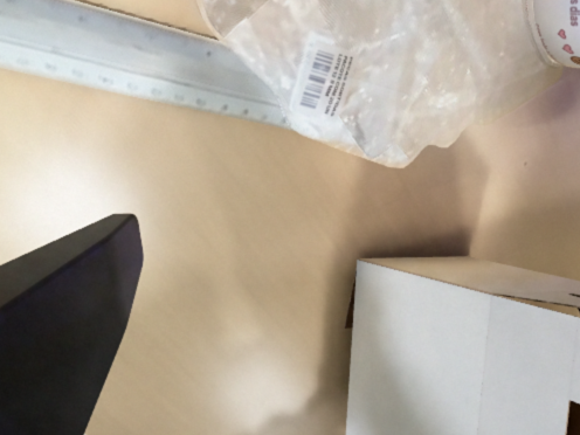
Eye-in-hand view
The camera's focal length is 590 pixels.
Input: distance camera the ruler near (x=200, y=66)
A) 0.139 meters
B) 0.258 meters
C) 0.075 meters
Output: B) 0.258 meters
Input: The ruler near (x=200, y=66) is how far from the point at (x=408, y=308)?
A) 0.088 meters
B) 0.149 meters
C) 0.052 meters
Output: B) 0.149 meters
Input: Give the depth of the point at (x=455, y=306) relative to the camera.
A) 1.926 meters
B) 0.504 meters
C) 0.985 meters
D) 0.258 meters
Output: D) 0.258 meters
